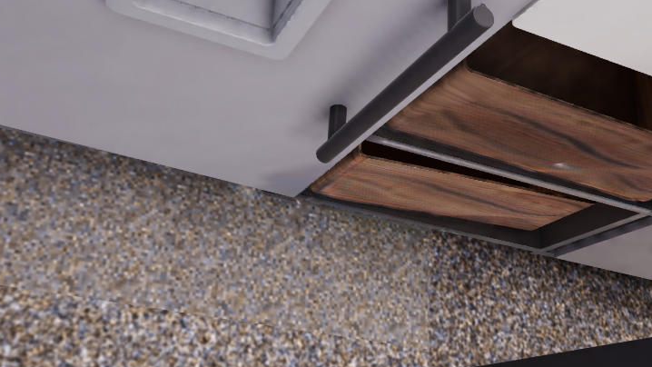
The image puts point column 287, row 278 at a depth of 0.70 m.
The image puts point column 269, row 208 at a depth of 0.72 m.
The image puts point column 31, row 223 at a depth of 0.61 m.
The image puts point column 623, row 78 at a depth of 0.74 m.
